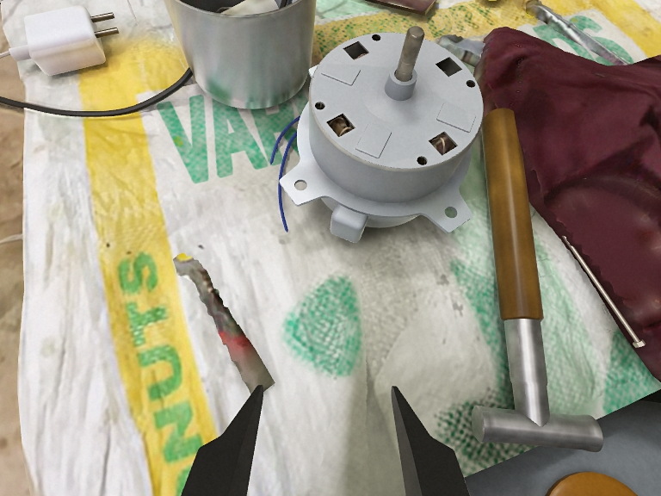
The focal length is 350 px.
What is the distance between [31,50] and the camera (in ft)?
0.883

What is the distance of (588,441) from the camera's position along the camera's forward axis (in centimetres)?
19.6

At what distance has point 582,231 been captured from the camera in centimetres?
25.7

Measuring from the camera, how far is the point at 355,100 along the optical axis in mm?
197

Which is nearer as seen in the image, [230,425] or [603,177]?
[230,425]

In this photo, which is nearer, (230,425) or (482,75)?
(230,425)

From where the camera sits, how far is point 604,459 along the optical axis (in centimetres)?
29.8

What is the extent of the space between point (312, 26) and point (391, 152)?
5.69 inches

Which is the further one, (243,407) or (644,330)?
(644,330)

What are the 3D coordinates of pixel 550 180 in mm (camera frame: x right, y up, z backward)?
(163, 50, -257)

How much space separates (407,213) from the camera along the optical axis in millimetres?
216

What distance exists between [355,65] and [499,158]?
0.432 ft

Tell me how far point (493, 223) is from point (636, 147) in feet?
0.363

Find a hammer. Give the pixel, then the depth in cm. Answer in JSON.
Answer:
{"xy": [498, 127], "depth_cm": 26.9}

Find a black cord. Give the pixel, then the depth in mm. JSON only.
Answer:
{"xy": [139, 108], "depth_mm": 280}

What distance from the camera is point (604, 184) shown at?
26.5 centimetres

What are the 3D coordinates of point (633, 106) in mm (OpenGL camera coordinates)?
(210, 98, -240)

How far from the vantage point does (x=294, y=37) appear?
243 mm

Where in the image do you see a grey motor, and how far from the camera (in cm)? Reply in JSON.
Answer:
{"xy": [405, 134], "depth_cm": 19.1}

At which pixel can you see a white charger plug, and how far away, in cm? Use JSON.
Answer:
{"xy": [78, 46], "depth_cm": 27.5}

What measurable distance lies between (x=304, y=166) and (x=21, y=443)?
238 mm
